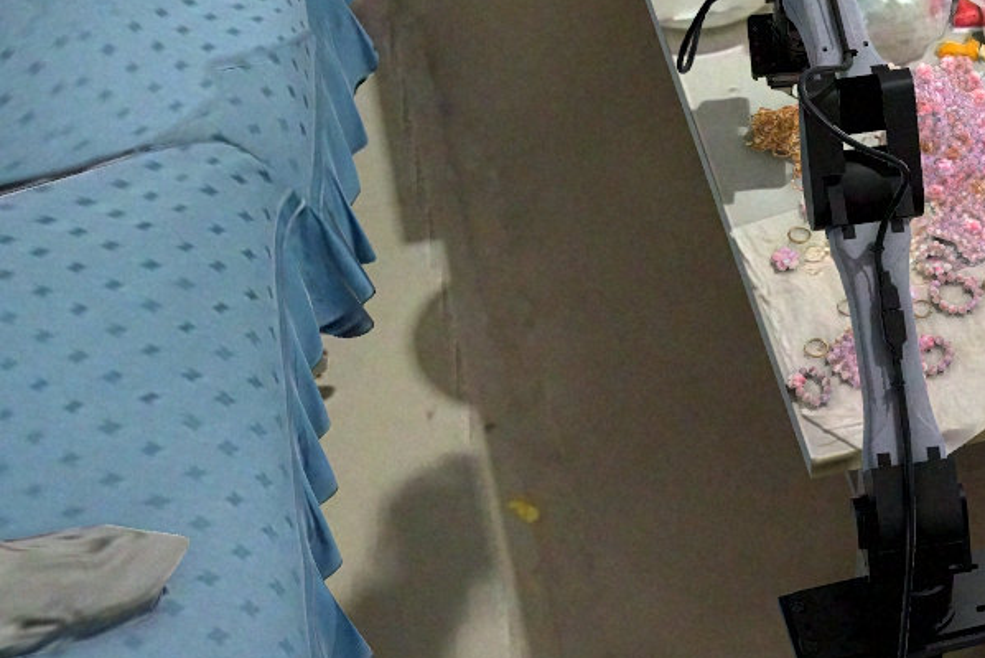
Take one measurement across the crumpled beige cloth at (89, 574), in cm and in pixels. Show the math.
True size ≈ 9.8 cm
Endpoints: (81, 526), (100, 633)
Size in the image = √((100 - 81)² + (633 - 526)²) = 109 px
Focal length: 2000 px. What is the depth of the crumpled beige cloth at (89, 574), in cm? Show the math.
Depth = focal length · true size / size in the image = 2000 · 9.8 / 109 = 179.8 cm
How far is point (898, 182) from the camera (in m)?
1.601
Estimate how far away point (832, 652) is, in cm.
162.5
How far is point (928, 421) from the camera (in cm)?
157.5
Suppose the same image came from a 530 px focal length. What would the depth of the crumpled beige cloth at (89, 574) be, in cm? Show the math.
Depth = focal length · true size / size in the image = 530 · 9.8 / 109 = 47.7 cm
